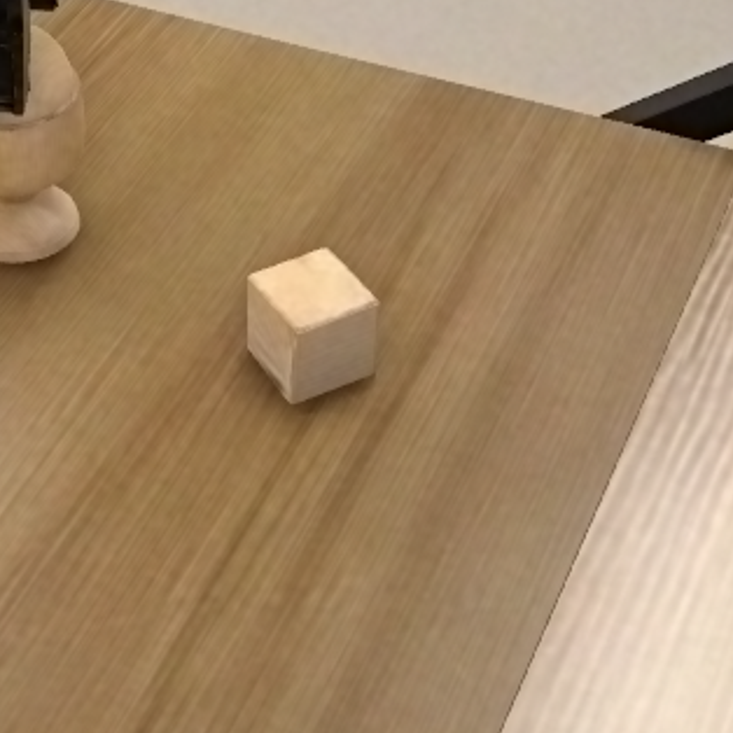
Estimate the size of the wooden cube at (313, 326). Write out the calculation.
True span ≈ 4.1 cm
Edges: (289, 261), (337, 387)
Span in the image = √((337 − 289)² + (387 − 261)²) = 135 px
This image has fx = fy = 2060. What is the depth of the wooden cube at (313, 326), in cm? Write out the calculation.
Depth = focal length × true span ÷ span in the image = 2060 × 4.1 ÷ 135 = 62.6 cm
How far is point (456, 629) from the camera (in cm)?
54.9
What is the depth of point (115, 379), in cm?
63.1
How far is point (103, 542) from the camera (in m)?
0.577
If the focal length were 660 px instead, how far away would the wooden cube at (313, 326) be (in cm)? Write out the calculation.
Depth = focal length × true span ÷ span in the image = 660 × 4.1 ÷ 135 = 20.0 cm
